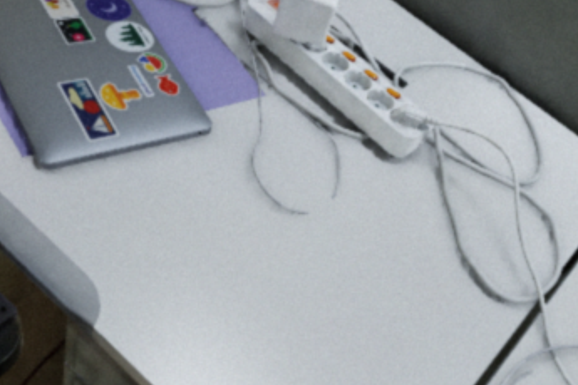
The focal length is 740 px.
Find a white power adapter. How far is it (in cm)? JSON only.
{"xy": [307, 5], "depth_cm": 94.9}
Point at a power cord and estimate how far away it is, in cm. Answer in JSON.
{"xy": [474, 268], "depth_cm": 89.1}
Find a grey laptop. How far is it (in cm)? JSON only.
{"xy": [101, 76], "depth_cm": 89.9}
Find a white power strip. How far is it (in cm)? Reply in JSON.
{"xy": [350, 89], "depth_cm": 97.0}
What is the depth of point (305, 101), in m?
1.006
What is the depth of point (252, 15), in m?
1.025
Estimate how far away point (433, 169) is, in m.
0.996
